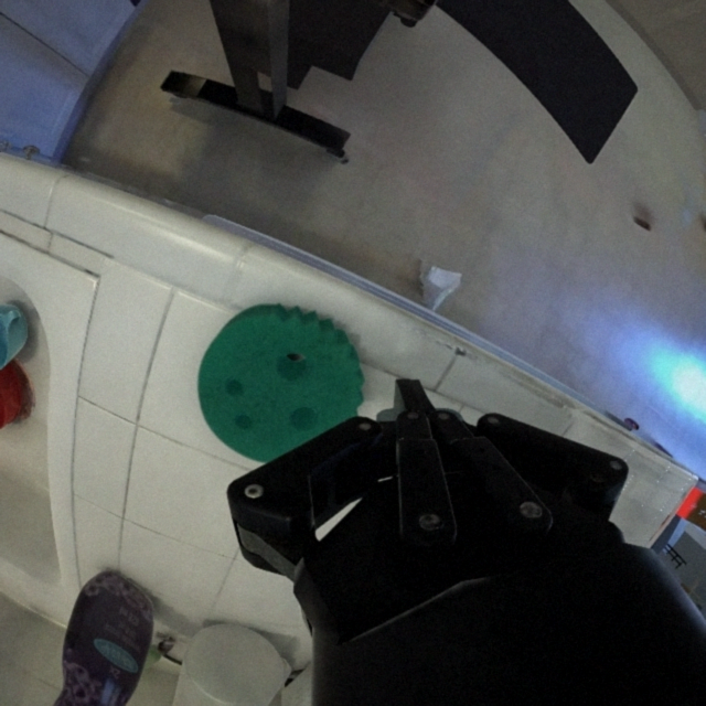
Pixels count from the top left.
Measure the purple dish soap bottle near [115, 609] to the green sponge near [265, 400], straight line. Give it in millimeters.
299mm

Estimate the camera's range to the spot at pixel [291, 517]. Give it in millimeters.
75mm

Quick check: how far is the spot at pixel [130, 590] from the spot at pixel [62, 111], in millimeters?
1294mm

Does the spot at pixel [130, 590] appear deeper in the image than the spot at pixel [1, 391]?
no

Estimate, in the real 3D scene, the distance from the spot at pixel [1, 391] to the spot at pixel [442, 562]. Give it in millimeters.
599mm

how far is the spot at pixel [503, 565] from the spot at pixel [242, 691] in real life
Give it in millimeters.
375mm

